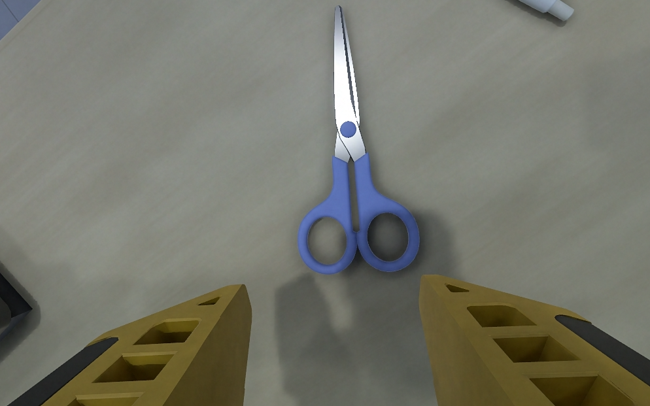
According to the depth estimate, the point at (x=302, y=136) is 17 centimeters from the camera.
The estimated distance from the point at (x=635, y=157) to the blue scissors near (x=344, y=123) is 15 centimeters.
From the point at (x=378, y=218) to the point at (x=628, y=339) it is 14 centimeters.
